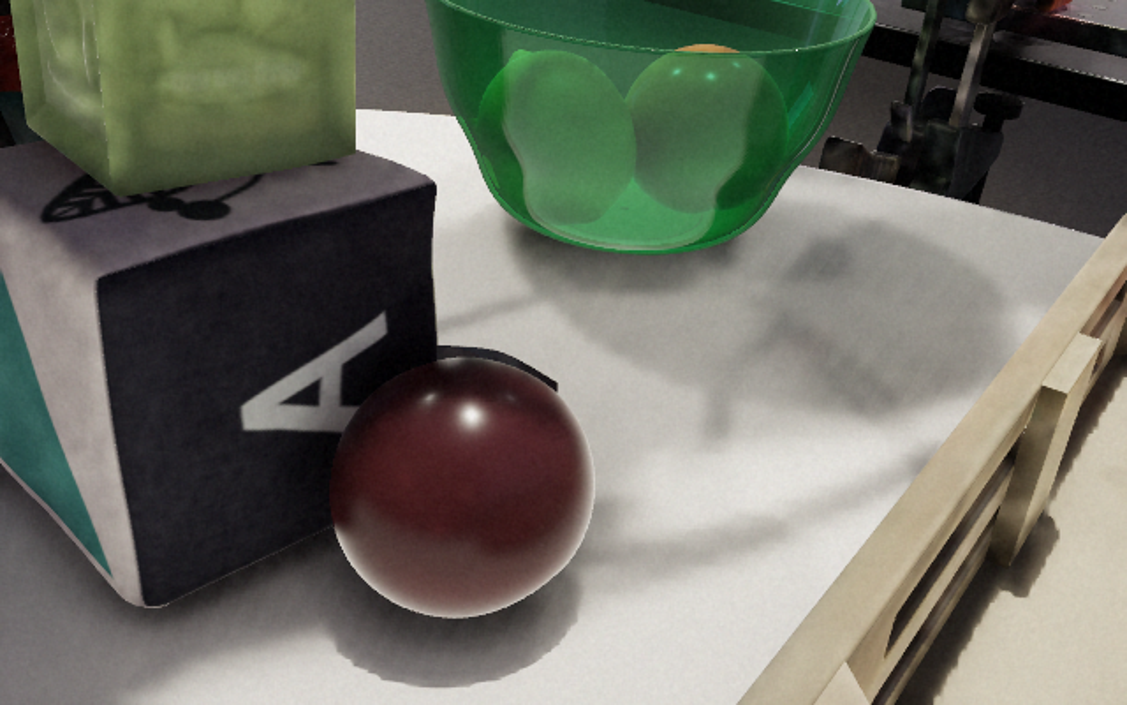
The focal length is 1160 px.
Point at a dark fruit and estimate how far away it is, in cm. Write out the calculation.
Pixel: (434, 476)
Opposite edges: (341, 546), (581, 426)
Apparent size = sqrt((581 - 341)^2 + (546 - 426)^2) = 268 px
True size: about 5.3 cm
Depth = focal length * true size / apparent size = 1160 * 5.3 / 268 = 22.9 cm
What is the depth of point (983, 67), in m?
0.55
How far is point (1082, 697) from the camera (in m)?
0.23
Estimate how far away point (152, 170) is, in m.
0.23
